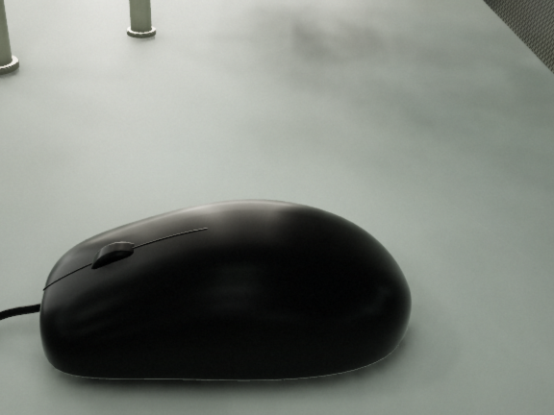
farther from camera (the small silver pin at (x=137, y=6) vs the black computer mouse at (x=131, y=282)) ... small silver pin
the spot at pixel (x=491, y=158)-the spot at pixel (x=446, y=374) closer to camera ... spot at pixel (x=446, y=374)
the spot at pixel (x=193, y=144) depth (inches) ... 13.5
